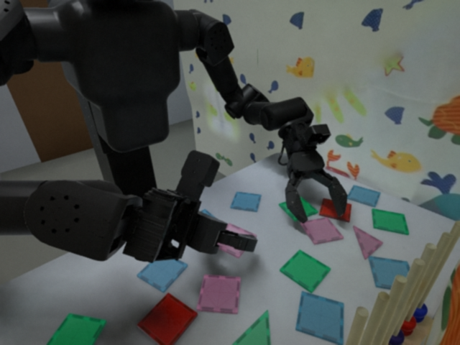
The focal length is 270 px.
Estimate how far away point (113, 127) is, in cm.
69.2
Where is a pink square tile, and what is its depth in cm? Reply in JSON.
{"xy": [215, 296], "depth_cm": 50.4}
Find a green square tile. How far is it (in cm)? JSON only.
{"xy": [307, 264], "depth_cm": 56.0}
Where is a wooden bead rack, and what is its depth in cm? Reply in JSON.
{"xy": [374, 333], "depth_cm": 28.7}
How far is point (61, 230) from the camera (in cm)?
29.7
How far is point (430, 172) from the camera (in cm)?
68.8
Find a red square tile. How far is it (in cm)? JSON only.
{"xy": [167, 313], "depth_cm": 47.9}
